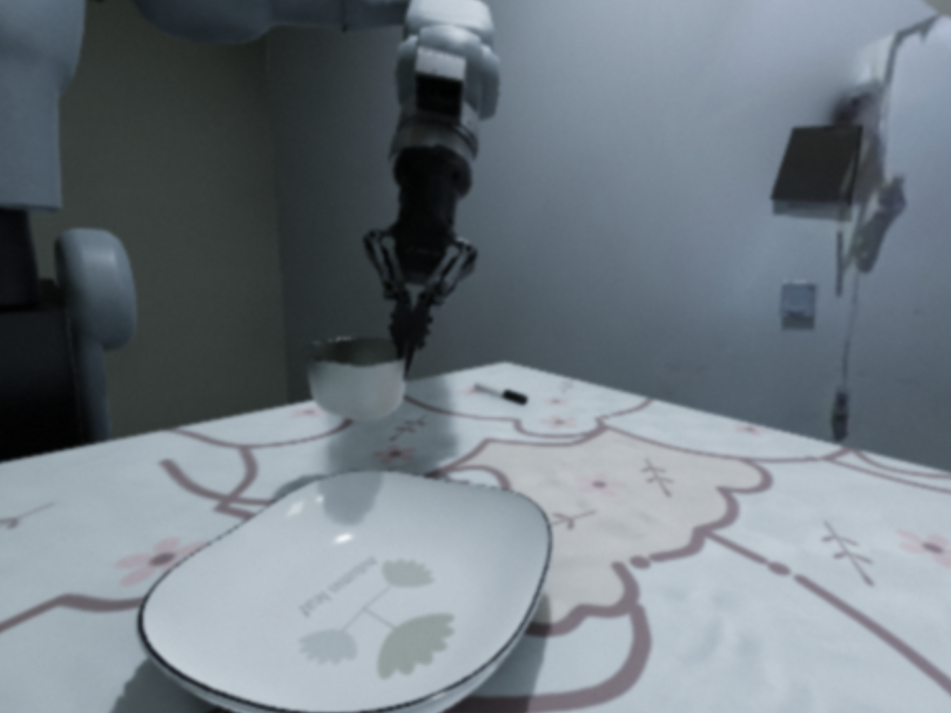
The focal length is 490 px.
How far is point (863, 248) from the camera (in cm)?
73.6
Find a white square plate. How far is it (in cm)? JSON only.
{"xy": [399, 588], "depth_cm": 28.6}
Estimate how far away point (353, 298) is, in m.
1.83
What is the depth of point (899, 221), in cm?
70.3
